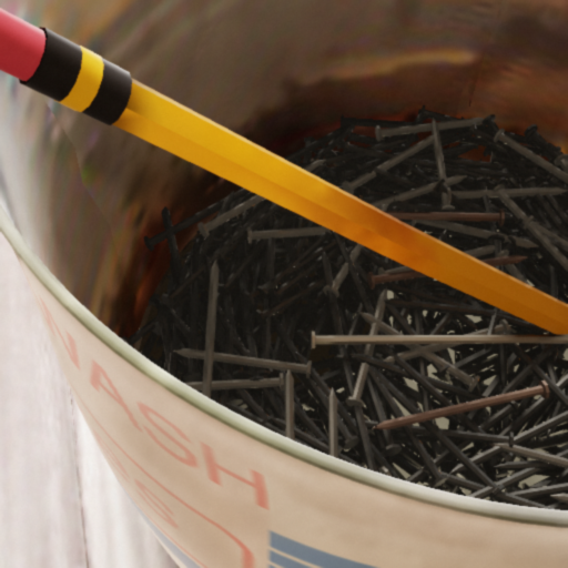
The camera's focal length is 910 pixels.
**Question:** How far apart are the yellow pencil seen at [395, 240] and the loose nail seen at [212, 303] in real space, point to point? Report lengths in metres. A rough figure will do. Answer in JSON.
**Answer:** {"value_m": 0.06}

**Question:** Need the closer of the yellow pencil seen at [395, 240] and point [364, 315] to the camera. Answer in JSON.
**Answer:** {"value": "yellow pencil seen at [395, 240]"}

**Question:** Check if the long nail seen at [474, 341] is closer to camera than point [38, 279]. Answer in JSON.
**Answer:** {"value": false}

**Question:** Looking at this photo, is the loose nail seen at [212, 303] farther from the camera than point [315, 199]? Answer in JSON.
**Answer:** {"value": true}

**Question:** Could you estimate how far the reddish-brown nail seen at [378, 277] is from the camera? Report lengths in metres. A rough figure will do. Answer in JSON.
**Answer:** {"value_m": 0.21}

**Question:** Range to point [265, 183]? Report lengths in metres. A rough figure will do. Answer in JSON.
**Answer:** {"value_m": 0.15}

